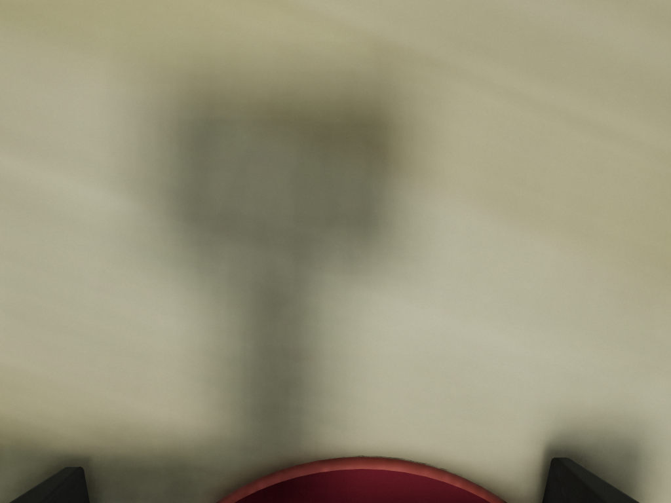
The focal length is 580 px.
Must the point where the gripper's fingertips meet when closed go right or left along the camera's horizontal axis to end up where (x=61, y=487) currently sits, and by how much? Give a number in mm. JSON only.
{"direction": "left", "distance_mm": 42}

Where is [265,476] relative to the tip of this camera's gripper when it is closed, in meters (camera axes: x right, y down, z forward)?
(-0.010, -0.002, 0.000)

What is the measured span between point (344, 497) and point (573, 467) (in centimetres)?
4.0

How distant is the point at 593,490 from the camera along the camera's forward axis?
0.090m

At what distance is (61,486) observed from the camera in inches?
3.73

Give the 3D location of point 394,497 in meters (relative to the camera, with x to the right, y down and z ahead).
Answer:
(0.011, 0.045, 0.105)

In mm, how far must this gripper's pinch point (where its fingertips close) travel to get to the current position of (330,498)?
3

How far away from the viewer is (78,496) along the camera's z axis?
0.102m

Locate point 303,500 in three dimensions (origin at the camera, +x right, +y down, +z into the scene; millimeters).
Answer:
(-6, 45, 105)

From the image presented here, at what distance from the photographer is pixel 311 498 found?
10.5cm

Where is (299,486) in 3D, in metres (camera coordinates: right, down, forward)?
(-0.007, 0.043, 0.105)

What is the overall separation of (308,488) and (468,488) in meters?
0.029

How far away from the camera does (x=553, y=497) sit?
10.4cm

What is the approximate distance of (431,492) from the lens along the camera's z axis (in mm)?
105

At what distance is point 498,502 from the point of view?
0.348ft

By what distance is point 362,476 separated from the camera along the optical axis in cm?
10.4

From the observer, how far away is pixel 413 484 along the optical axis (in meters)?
0.105
